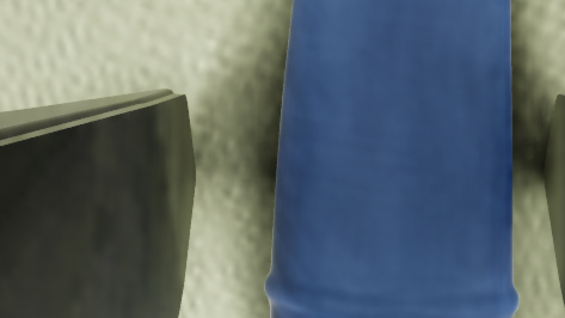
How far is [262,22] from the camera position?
12.0 centimetres

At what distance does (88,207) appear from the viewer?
0.076 m

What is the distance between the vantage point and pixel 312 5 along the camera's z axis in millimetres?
111

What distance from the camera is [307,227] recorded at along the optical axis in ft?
0.372

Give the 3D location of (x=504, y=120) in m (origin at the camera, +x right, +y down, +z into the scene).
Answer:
(0.020, -0.003, 0.110)

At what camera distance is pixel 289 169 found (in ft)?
0.373

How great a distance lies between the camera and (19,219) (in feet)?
0.204

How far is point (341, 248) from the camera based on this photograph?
0.368 ft

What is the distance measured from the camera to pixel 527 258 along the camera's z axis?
123 millimetres

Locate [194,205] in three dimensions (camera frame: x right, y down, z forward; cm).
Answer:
(-0.9, 0.5, 12.5)

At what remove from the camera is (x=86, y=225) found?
0.249 feet

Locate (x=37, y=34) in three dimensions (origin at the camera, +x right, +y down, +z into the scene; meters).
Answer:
(-0.024, -0.012, 0.124)
